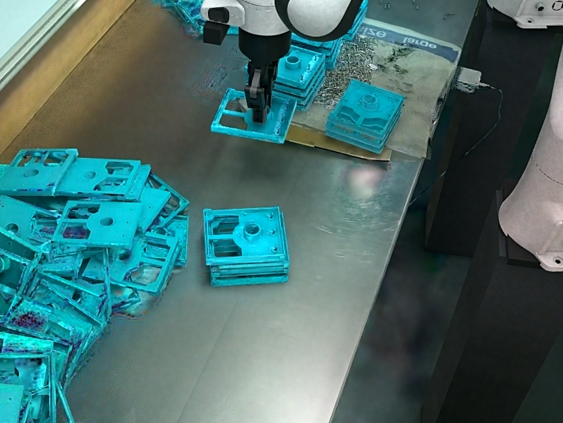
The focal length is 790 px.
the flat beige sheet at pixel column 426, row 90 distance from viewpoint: 4.8ft
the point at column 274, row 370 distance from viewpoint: 3.5ft
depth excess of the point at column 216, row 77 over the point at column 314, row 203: 0.7ft
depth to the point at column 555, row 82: 3.6ft
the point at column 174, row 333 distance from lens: 3.6ft
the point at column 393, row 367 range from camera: 6.4ft
